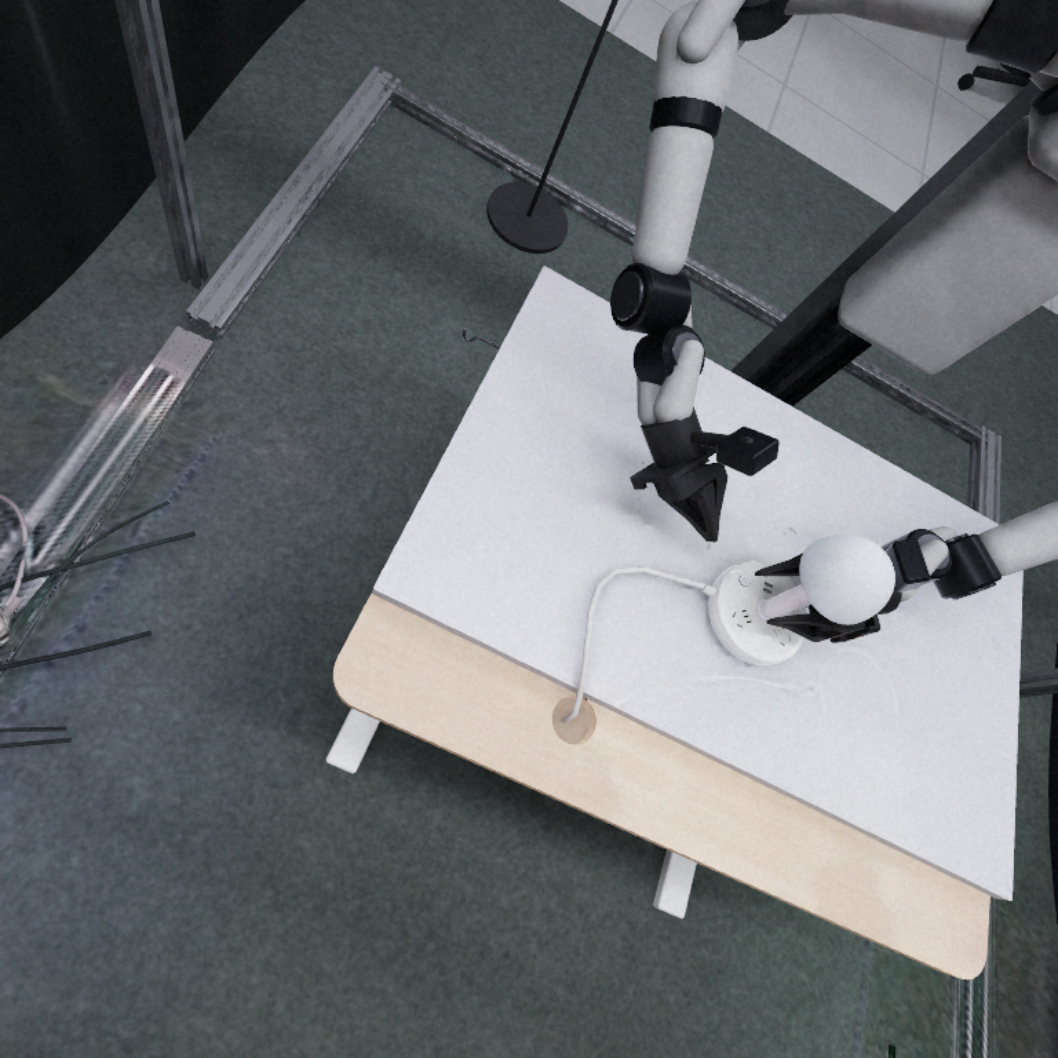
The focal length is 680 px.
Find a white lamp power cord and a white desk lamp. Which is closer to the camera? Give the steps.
White lamp power cord: at (586, 663), depth ≈ 69.3 cm
White desk lamp: at (854, 588), depth ≈ 61.7 cm
Comparison: 61.7 < 69.3
Closer: white desk lamp
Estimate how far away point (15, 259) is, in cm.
118.9
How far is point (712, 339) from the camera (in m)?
1.839
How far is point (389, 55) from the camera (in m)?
1.832
